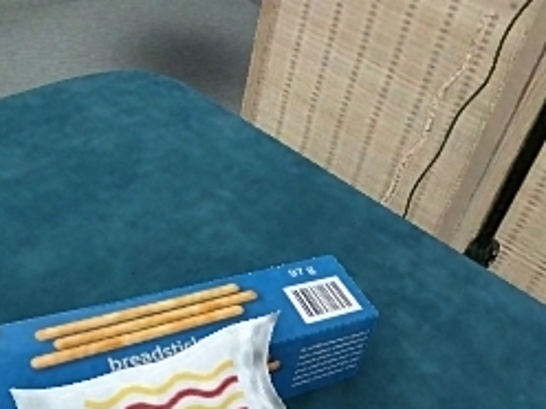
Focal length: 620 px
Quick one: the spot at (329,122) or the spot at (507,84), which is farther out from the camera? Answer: the spot at (329,122)
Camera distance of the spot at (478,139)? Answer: ~953 mm
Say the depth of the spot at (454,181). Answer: ~1004 mm
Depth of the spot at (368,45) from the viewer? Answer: ~1013 mm
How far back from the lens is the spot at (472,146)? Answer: ~963 mm
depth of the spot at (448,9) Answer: ~913 mm
